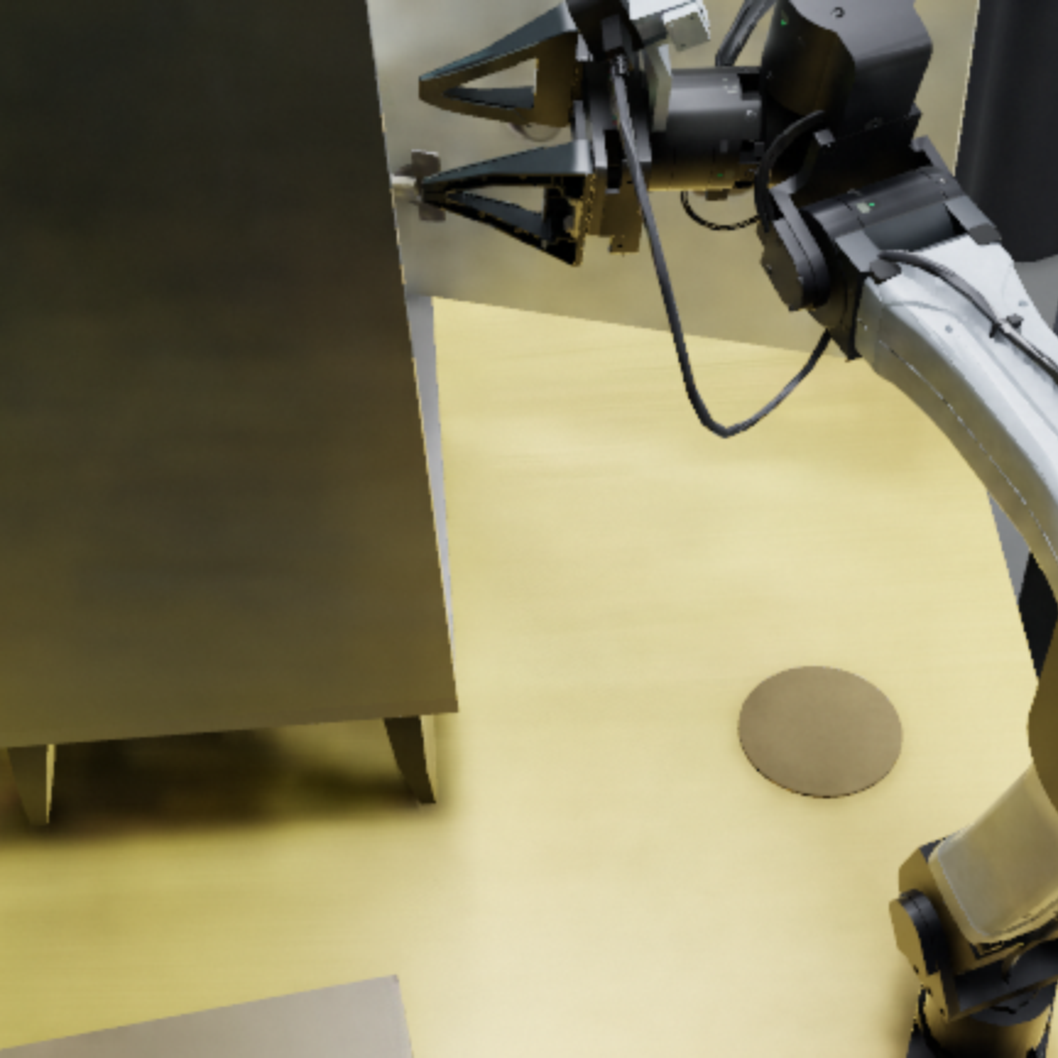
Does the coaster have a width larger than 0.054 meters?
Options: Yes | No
Yes
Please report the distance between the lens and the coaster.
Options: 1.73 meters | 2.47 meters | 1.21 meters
1.21 meters
